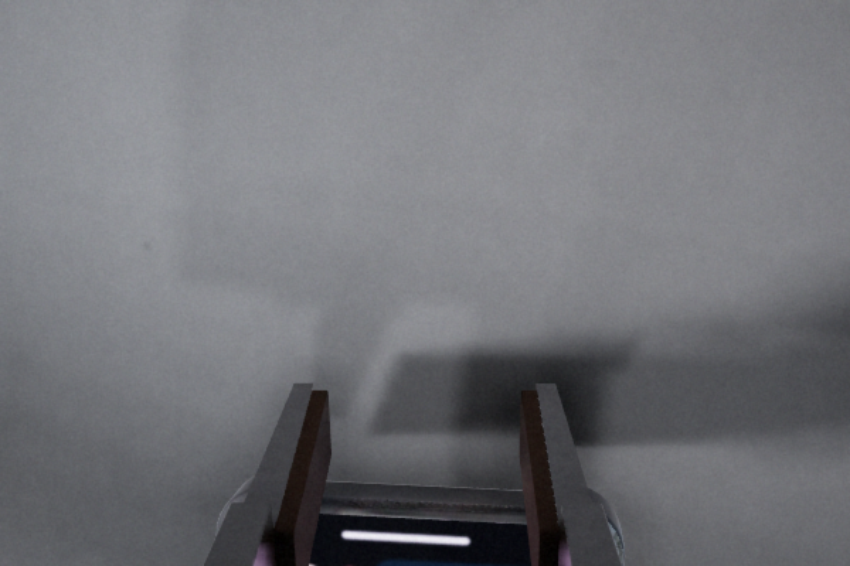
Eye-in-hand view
end effector lateral offset to pixel (72, 561): left by 7.7 cm
vertical aim offset for pixel (72, 561), gripper frame: down by 3.8 cm
claw alignment to pixel (384, 287): left by 0.8 cm; up by 2.2 cm
TCP correction for pixel (193, 224): left by 4.7 cm; up by 3.4 cm
forward gap from fingertips along the approach axis to pixel (72, 561): 0.6 cm
pixel (384, 287) ahead of fingertips along the tool axis: 1.5 cm
